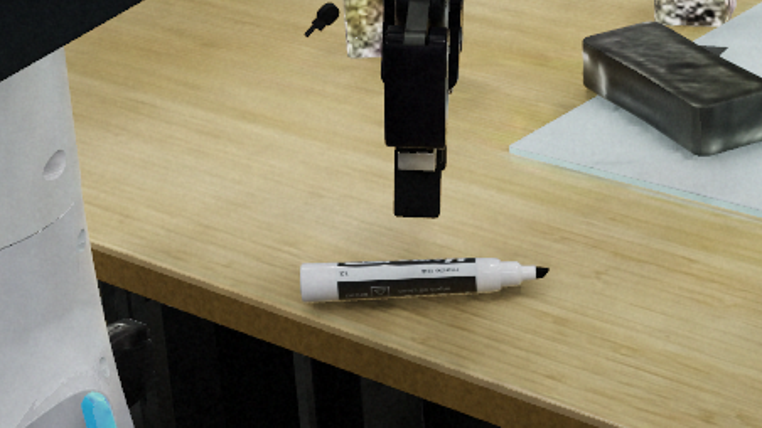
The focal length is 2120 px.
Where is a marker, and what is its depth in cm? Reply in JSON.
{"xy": [341, 280], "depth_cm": 97.6}
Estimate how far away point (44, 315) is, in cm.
69.2
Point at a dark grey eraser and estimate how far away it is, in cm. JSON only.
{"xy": [697, 93], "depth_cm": 111.5}
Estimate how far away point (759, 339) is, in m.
0.93
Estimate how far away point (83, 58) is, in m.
1.32
